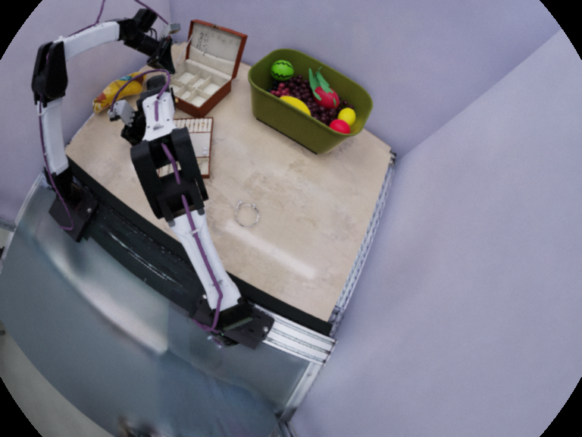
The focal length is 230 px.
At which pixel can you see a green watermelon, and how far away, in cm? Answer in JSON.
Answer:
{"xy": [286, 70], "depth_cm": 63.0}

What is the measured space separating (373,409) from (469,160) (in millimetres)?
602

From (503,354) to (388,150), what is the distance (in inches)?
32.64

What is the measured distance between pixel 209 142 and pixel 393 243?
624 mm

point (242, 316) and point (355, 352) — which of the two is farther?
point (355, 352)

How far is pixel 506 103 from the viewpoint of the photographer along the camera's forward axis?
33.1 centimetres

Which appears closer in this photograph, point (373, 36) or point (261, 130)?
point (373, 36)

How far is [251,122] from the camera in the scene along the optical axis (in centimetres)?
70.5

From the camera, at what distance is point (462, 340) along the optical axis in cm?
25.1

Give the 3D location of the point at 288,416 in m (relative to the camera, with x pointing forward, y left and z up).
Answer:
(0.495, 0.008, -0.582)

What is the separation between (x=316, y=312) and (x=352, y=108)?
0.666 metres

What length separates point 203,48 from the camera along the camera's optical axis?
60.6 cm

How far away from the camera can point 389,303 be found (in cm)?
49.3

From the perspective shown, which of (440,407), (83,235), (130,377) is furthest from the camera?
(83,235)

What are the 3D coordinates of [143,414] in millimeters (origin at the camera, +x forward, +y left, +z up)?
(388, 431, -573)

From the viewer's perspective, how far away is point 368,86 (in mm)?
661

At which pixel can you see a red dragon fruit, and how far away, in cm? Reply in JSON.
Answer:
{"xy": [323, 93], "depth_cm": 65.6}

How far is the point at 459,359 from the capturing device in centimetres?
23.4

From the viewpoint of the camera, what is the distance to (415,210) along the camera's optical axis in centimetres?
59.3

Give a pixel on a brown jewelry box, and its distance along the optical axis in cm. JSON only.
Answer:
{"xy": [221, 66], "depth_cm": 64.4}
